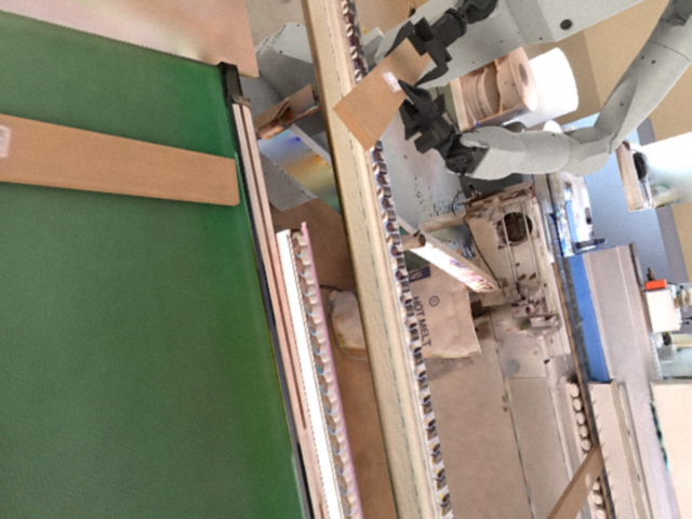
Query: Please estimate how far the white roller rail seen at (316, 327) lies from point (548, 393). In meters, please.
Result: 1.37
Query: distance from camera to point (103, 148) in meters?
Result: 0.66
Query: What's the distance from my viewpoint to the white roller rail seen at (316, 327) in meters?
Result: 0.85
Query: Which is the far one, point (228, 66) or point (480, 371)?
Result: point (480, 371)
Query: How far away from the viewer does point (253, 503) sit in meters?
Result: 0.75
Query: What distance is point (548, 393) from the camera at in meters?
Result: 1.83
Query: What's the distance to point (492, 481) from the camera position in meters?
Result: 2.03
